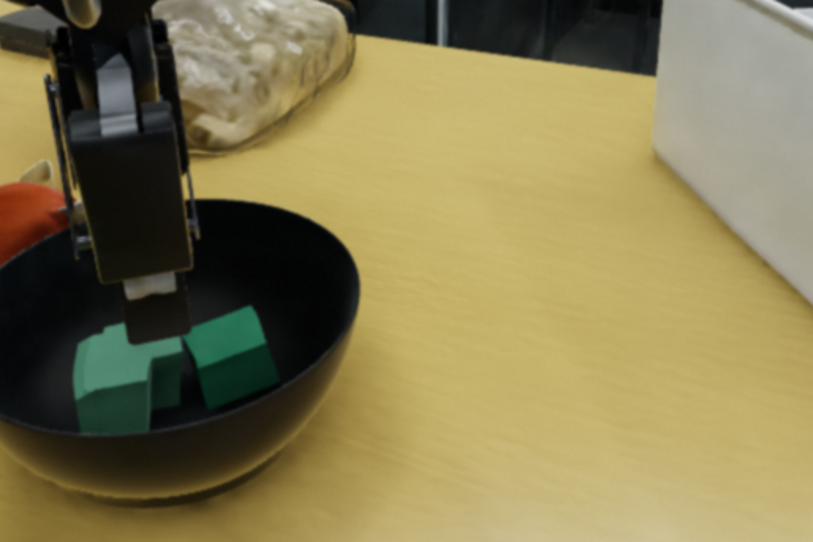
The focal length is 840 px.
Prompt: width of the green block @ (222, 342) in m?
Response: 0.038 m.

